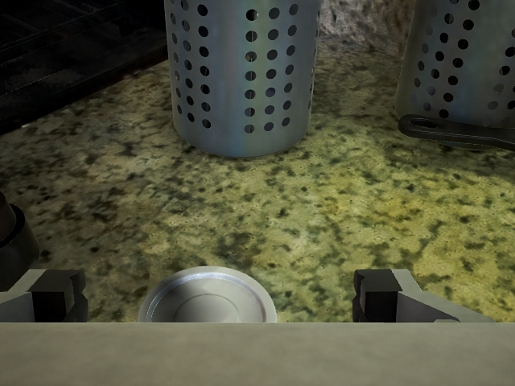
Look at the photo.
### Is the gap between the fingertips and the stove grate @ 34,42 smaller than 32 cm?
No.

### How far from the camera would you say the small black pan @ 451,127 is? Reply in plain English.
The depth of the small black pan @ 451,127 is 44.2 cm.

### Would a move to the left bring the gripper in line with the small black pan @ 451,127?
No.

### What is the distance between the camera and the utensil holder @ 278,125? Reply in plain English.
The scene depth at the utensil holder @ 278,125 is 44.1 cm.

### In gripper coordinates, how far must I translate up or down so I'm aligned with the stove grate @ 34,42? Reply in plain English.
The gripper's vertical error to the stove grate @ 34,42, expressed in its own frame, is 6.3 cm up.

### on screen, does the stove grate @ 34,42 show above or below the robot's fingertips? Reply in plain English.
In the photo, the stove grate @ 34,42 is above the robot's fingertips.

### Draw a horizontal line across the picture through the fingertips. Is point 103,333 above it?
No.

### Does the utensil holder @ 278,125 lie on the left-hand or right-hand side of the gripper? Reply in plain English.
The utensil holder @ 278,125 is positioned to the gripper's right.

